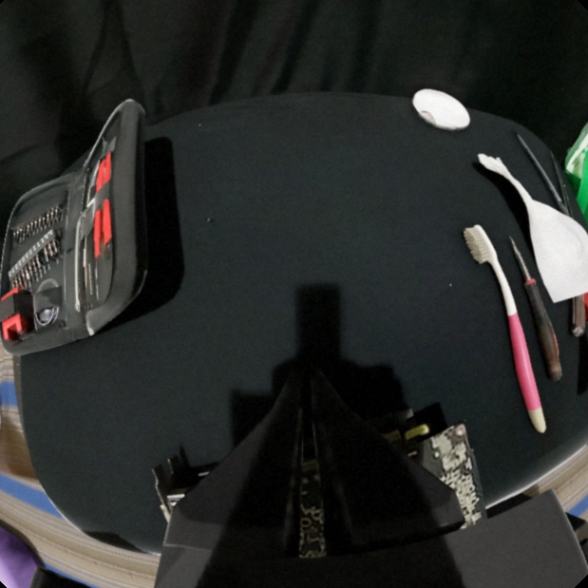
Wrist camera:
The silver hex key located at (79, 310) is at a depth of 7 inches.
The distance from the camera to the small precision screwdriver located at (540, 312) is 6 inches.
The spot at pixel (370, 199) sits 8 inches from the camera.
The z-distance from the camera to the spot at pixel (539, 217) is 7 inches.
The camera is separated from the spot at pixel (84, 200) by 7 inches.
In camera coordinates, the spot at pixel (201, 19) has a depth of 6 inches.
